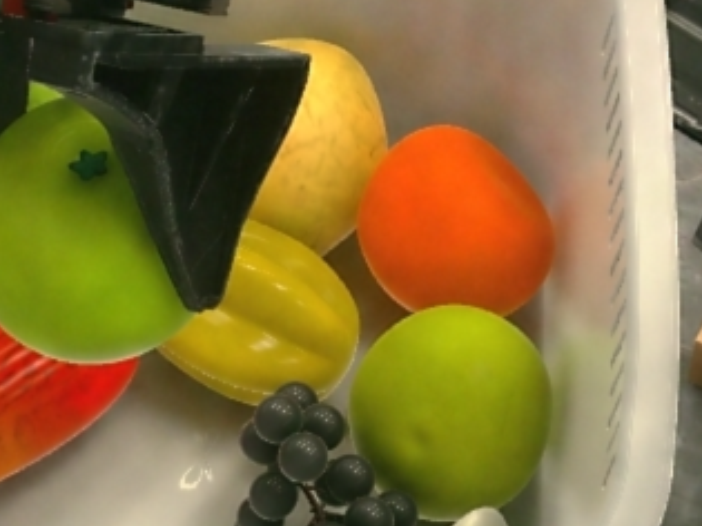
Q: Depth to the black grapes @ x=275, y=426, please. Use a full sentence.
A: The image puts the black grapes @ x=275, y=426 at a depth of 1.15 meters.
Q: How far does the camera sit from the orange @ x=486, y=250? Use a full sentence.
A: The orange @ x=486, y=250 sits 1.22 meters from the camera.
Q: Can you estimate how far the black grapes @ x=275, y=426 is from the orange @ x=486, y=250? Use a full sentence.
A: As the crow flies, the orange @ x=486, y=250 to the black grapes @ x=275, y=426 is 0.11 meters.
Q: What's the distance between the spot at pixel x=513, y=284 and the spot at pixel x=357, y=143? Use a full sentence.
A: The Euclidean distance from the spot at pixel x=513, y=284 to the spot at pixel x=357, y=143 measures 0.08 meters.
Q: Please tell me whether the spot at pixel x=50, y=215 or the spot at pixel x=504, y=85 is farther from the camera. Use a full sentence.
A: Looking at the spot at pixel x=50, y=215 and the spot at pixel x=504, y=85, the one further back is the spot at pixel x=504, y=85.
